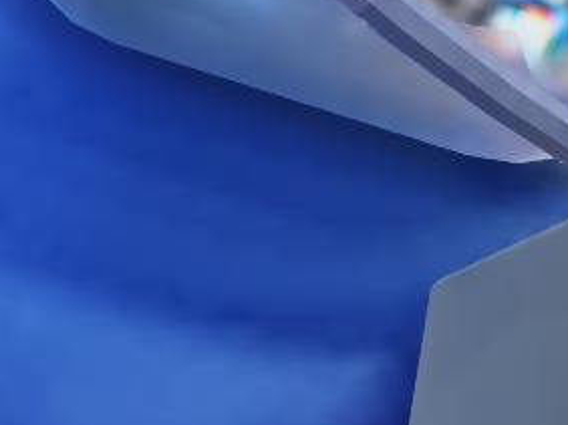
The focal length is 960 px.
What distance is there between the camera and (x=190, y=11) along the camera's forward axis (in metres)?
0.12

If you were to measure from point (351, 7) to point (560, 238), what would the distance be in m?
0.03

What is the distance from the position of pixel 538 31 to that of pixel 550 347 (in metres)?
0.05

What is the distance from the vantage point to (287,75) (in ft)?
0.42

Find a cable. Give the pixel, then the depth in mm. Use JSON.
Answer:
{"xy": [526, 109], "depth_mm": 99}

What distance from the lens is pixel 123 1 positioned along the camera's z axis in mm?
124

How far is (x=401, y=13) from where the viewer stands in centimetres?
9.2

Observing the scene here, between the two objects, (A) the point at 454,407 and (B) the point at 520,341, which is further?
(A) the point at 454,407

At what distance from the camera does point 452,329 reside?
0.12 m

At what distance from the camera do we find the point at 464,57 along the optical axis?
95 mm

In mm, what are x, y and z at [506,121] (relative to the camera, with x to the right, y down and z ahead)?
(23, -9, 100)

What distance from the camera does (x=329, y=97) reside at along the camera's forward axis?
13.2cm

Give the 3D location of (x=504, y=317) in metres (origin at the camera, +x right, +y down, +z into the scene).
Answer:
(0.021, 0.010, 0.092)

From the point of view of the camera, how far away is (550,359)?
74mm
